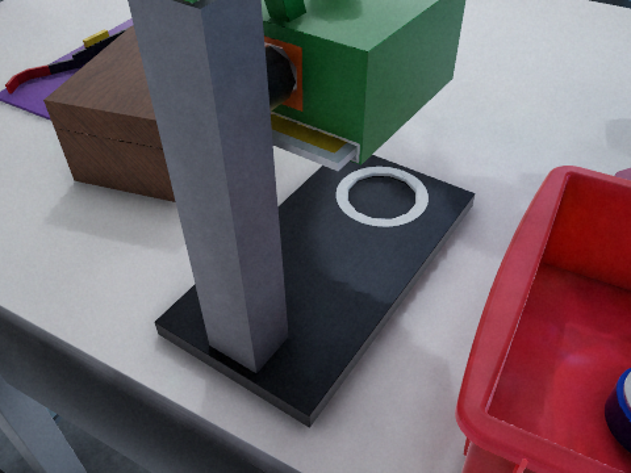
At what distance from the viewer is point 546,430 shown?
0.293 m

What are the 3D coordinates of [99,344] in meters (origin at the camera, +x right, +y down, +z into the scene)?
(-0.121, 0.061, 0.340)

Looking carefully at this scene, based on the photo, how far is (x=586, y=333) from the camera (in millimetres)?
333

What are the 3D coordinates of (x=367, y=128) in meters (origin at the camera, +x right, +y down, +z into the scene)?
(0.021, -0.043, 0.240)

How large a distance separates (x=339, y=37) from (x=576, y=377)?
0.214 metres

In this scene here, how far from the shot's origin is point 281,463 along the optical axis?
29.1 centimetres

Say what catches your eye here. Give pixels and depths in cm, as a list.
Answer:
- flat panel (314, 149): 24.6 cm
- stand (278, 279): 28.8 cm

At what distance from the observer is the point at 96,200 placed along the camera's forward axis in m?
0.428

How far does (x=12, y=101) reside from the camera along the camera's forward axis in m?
0.516

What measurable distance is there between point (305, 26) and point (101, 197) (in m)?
0.253

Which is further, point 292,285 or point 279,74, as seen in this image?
point 292,285

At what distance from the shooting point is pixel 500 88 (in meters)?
0.526

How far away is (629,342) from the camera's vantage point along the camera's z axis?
0.328m

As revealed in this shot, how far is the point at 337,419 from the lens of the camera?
0.998ft

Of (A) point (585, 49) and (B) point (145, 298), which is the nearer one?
(B) point (145, 298)

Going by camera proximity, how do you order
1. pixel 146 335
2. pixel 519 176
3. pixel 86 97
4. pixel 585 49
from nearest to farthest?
1. pixel 146 335
2. pixel 86 97
3. pixel 519 176
4. pixel 585 49

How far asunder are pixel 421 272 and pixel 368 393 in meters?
0.088

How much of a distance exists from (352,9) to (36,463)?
0.906 metres
